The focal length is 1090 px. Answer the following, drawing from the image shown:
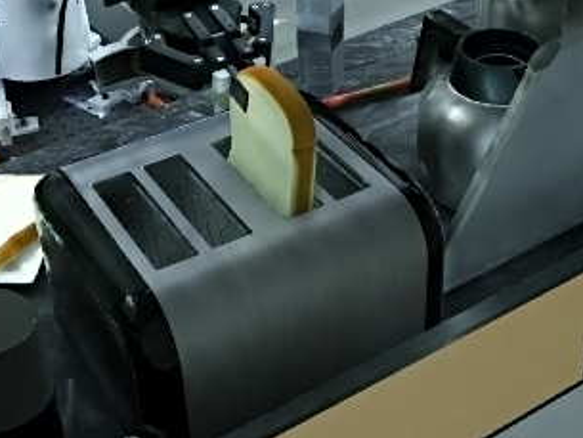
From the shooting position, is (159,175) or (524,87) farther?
(159,175)

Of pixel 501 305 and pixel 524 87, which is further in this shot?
pixel 501 305

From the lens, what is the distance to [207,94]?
4.567ft

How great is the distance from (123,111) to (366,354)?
0.772 m

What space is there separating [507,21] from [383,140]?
225mm

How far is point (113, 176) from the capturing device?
3.025ft

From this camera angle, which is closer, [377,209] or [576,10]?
[377,209]

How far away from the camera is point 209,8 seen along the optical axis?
926mm

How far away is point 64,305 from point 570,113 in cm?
46.1

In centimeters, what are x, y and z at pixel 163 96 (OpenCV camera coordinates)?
(-18.5, -17.6, 156.4)

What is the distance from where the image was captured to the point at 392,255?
87.7cm

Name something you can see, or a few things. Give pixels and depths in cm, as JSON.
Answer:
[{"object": "bread slice", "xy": [268, 123], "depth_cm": 85.6}, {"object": "grey rectangular panel", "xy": [572, 167], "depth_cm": 100.4}]

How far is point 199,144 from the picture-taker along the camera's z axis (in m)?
0.957

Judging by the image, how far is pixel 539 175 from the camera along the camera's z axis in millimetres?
970

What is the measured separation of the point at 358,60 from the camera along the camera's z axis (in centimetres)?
145.0

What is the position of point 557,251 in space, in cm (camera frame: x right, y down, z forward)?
(26.8, 3.2, 112.2)

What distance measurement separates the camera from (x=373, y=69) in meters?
1.428

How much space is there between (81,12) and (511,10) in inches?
24.26
